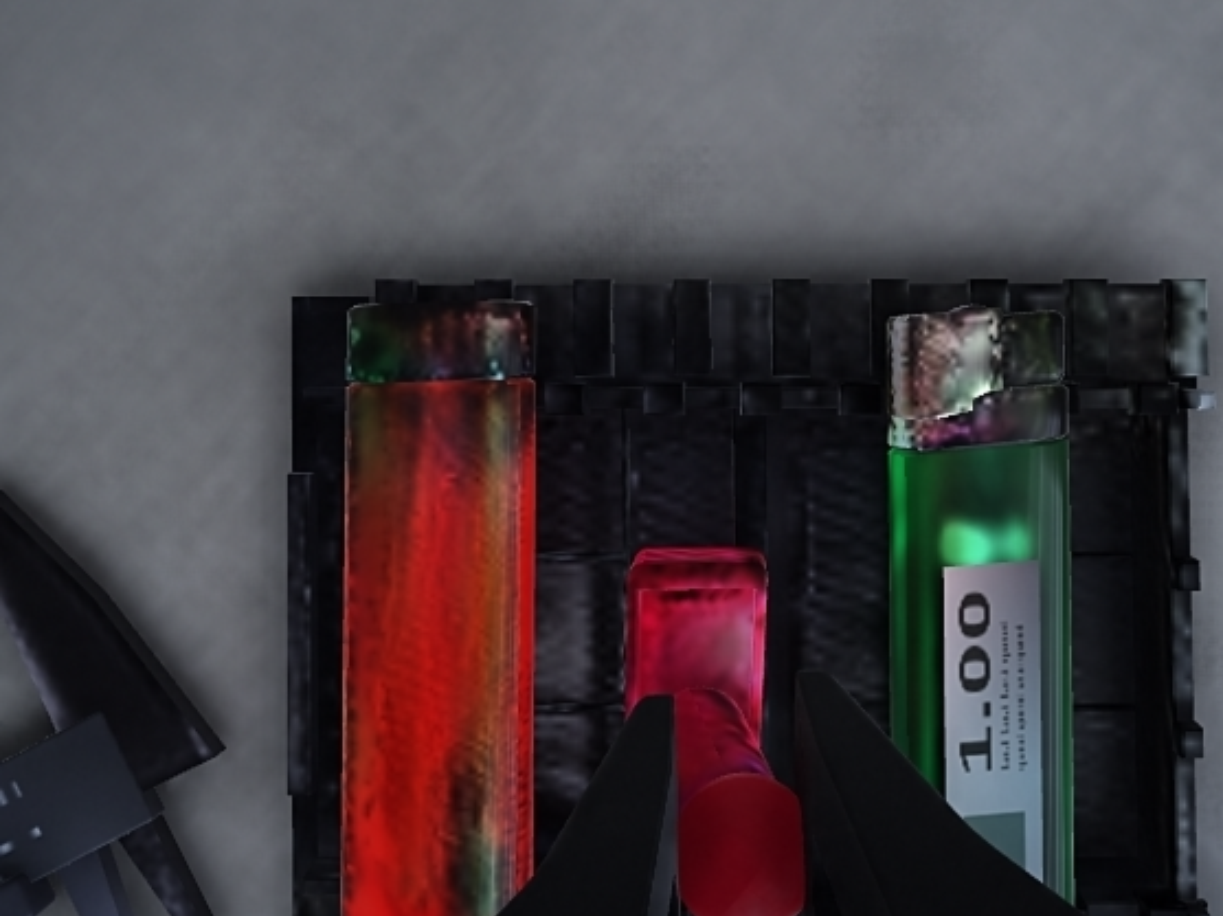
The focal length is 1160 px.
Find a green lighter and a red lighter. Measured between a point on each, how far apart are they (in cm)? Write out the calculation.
Green lighter: pixel (971, 611), depth ≈ 12.8 cm
Red lighter: pixel (433, 831), depth ≈ 12.8 cm
Offset across the image ≈ 6.4 cm
Depth offset = 12.8 - 12.8 = 0.0 cm
Straight-line distance = √(offset across the image² + depth offset²) = √(6.4² + 0.0²) = 6.4 cm
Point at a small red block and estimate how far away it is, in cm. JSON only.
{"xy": [723, 789], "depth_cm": 10.5}
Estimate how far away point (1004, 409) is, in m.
0.129
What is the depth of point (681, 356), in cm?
14.4
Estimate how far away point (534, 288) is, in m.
0.146
